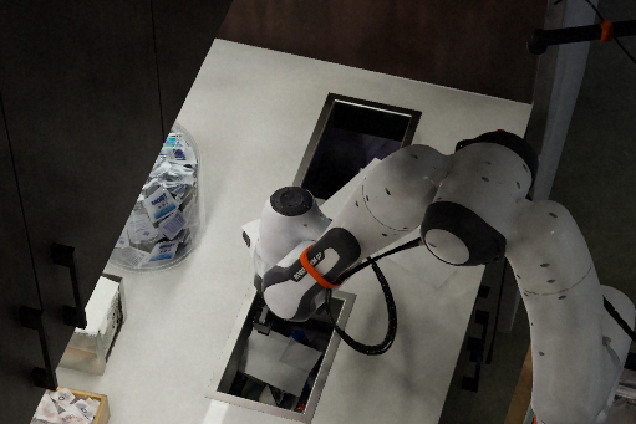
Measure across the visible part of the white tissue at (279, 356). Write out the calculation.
Actual size ≈ 8.7 cm
Edges: (268, 382), (287, 338)
Size in the image = √((287 - 268)² + (382 - 338)²) = 48 px
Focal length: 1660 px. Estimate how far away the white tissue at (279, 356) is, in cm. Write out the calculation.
Distance = focal length × actual size / size in the image = 1660 × 8.7 / 48 = 300.9 cm
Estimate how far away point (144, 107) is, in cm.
224.0
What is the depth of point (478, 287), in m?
2.953
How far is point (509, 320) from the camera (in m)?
3.833
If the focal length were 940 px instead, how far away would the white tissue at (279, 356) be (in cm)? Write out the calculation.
Distance = focal length × actual size / size in the image = 940 × 8.7 / 48 = 170.4 cm
